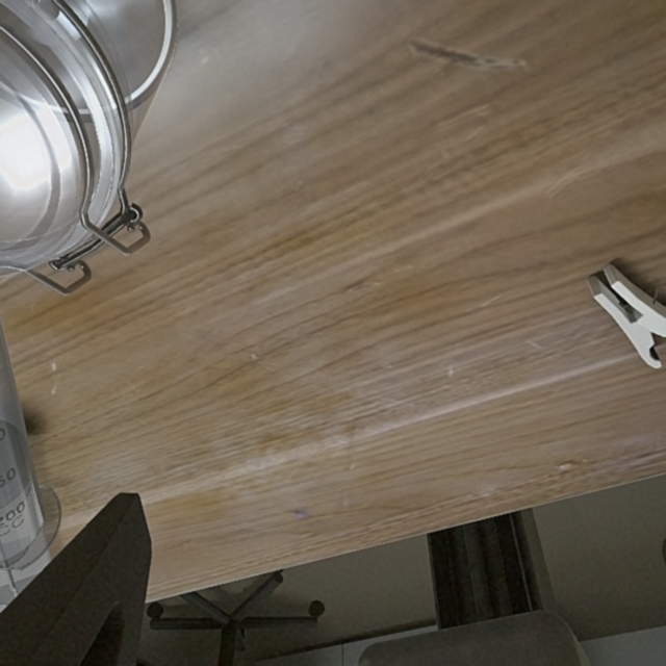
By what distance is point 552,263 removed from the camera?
0.892 feet

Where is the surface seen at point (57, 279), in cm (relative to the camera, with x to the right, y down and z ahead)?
(-11.4, -2.2, 27.6)

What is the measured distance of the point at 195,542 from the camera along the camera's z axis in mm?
427

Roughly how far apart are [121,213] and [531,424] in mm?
247

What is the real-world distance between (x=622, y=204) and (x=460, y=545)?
0.501 m

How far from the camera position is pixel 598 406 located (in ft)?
1.099

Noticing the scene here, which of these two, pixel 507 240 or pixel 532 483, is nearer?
pixel 507 240

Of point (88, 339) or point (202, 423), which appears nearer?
point (88, 339)

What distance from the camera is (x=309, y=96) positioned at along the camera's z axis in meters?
0.222

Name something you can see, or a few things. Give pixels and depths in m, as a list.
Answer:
- white clothespin [645, 312]: 0.275 m

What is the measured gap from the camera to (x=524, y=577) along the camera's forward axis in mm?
625

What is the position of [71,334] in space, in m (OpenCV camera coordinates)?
(-0.117, 0.001, 0.298)

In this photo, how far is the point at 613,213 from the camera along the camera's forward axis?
0.838 feet

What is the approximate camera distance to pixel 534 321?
0.965 ft

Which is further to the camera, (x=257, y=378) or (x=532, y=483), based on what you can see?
(x=532, y=483)

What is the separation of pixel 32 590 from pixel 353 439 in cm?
28.2

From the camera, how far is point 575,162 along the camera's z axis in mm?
240

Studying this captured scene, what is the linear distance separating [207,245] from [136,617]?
18.5 cm
